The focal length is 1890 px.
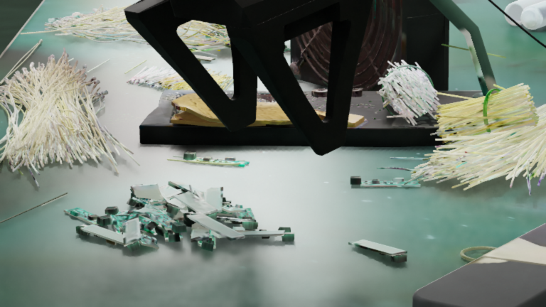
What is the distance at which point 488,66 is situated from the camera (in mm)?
1122

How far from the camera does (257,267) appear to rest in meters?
0.855

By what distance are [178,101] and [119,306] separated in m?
0.298

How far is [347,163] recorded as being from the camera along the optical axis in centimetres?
103.9

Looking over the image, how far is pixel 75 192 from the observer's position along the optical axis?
984 millimetres

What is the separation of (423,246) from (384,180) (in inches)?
4.45

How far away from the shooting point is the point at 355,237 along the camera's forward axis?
901 millimetres

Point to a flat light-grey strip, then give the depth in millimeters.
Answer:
[207,222], 896 millimeters

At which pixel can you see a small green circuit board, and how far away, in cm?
[228, 161], 103.9 cm

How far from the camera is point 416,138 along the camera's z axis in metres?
1.073

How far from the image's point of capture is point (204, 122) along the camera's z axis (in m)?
1.072

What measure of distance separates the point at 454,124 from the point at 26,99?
294 mm

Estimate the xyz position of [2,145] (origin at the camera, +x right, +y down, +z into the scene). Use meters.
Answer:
(-0.156, -0.005, 1.088)

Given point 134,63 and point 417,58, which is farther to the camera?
point 134,63

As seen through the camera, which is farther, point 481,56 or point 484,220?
point 481,56

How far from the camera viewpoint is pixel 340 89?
2.764ft

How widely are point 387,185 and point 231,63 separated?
352 mm

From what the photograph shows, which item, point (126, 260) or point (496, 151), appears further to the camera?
point (496, 151)

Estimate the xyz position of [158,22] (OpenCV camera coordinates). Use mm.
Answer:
(-54, -62, 894)
